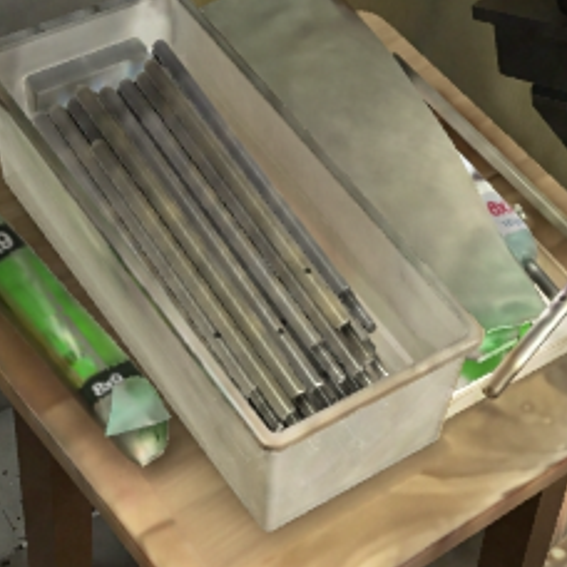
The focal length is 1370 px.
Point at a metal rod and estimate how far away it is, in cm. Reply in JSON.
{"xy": [277, 424], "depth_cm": 60.9}
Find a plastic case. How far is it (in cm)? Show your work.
Location: (416, 324)
Edges: (66, 15), (396, 462)
Size in pixels = √((396 - 66)² + (462 - 15)²) = 556 px
Actual size ≈ 27.3 cm
Distance = focal length · actual size / size in pixels = 1370 · 27.3 / 556 = 67.3 cm
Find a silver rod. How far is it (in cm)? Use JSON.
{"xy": [501, 374], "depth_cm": 52.8}
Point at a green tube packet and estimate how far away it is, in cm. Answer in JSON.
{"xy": [103, 374], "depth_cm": 62.1}
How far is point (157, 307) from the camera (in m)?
0.574
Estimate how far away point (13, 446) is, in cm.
110.8
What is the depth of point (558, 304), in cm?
54.4
